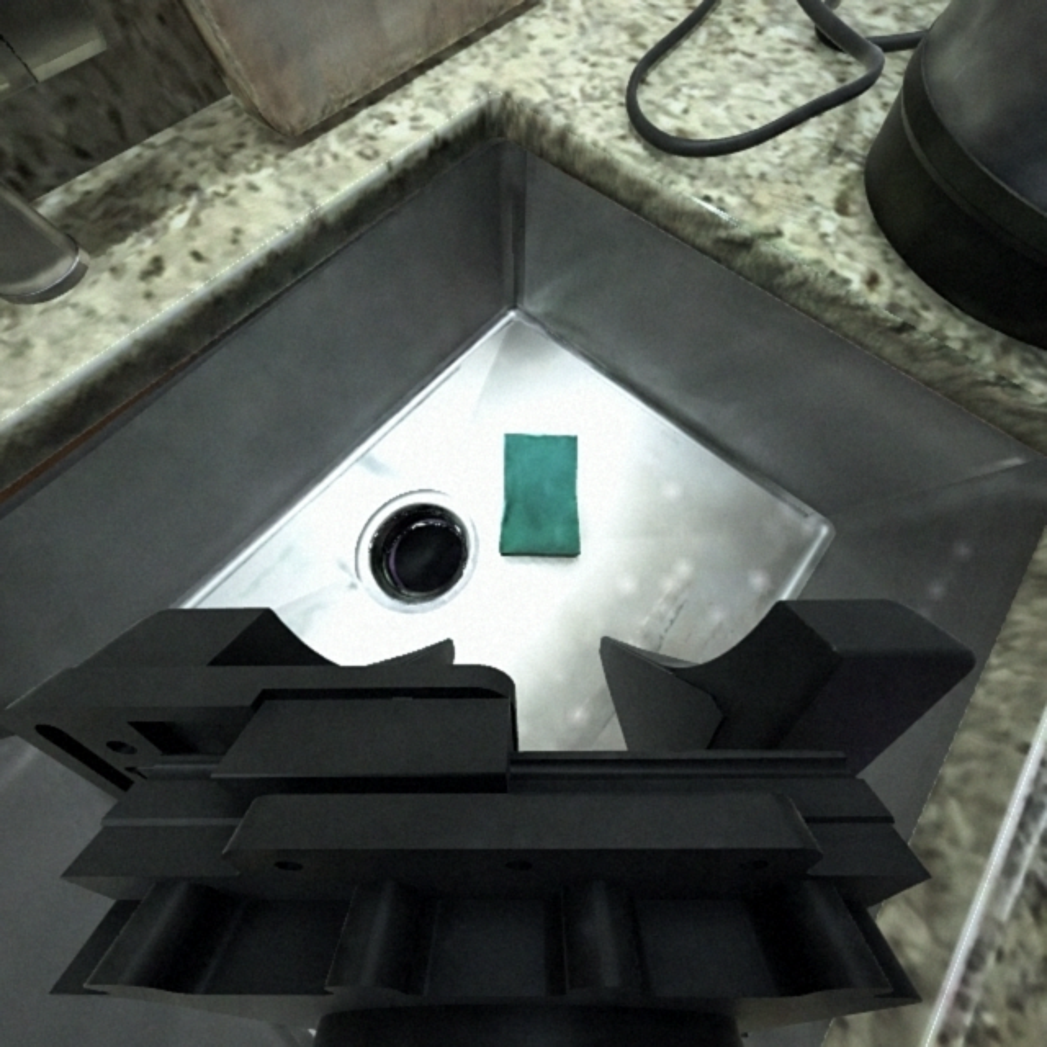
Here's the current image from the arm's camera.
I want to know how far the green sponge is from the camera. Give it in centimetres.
27
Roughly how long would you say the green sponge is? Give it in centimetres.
11
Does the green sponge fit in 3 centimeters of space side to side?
No
